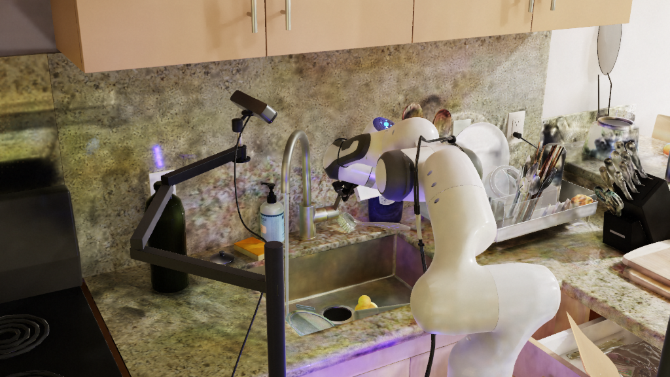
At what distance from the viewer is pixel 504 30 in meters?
1.92

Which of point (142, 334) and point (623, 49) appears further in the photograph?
point (623, 49)

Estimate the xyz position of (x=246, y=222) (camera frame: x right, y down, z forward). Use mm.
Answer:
(-253, 99, 2064)

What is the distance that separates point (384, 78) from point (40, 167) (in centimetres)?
98.8

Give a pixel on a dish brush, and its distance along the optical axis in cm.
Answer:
[347, 226], 213.8 cm

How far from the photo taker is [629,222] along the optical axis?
198.3 cm

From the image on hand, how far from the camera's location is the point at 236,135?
1.96 m

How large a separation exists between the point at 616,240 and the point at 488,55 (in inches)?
27.74

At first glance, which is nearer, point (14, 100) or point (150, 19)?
point (150, 19)

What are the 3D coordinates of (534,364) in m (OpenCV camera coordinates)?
(0.468, 0.411, 1.683)

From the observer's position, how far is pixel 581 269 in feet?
6.35

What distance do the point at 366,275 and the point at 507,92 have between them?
2.582 ft

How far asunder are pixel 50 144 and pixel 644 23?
6.909 ft

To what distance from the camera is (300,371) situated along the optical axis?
1.53 meters

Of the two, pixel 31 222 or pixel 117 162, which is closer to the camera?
pixel 31 222

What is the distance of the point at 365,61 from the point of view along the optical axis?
208.9 centimetres

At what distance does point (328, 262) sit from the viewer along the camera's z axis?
209.6 centimetres

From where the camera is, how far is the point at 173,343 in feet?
5.22
